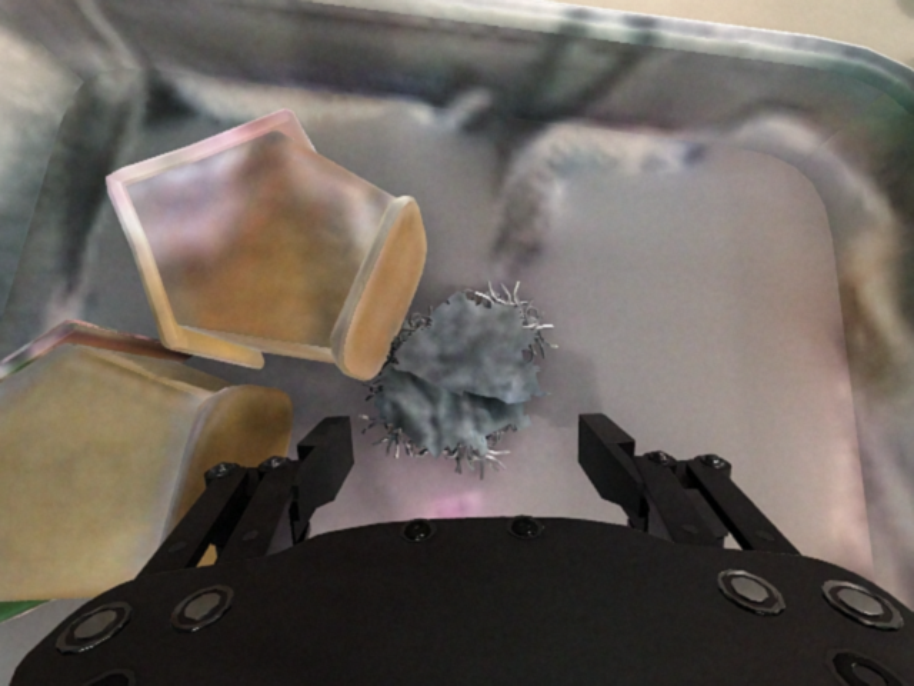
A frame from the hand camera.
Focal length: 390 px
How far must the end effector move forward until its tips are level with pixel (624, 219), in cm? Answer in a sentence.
The gripper's remaining advance to be level with pixel (624, 219) is 4.8 cm.
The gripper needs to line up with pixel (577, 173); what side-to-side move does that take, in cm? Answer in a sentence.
The lateral offset of pixel (577, 173) from the gripper fingertips is 4.5 cm right.
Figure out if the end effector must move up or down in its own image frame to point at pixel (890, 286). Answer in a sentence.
In the camera picture, the jaws need to travel toward pixel (890, 286) by going up.
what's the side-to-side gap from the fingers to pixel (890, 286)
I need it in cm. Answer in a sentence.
The TCP must translate sideways to align with pixel (890, 286), by 14.0 cm right.
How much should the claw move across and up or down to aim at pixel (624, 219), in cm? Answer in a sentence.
The in-plane displacement between the gripper axis and pixel (624, 219) amounts to 6.1 cm right and 6.9 cm up.
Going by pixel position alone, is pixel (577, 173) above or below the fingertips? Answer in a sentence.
In the picture, pixel (577, 173) is above the fingertips.
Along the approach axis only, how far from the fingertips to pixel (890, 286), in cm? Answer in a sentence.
The remaining forward travel before the fingers are even with pixel (890, 286) is 2.3 cm.
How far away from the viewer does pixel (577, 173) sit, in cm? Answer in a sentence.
From where the picture was taken, pixel (577, 173) is about 15.0 cm away.
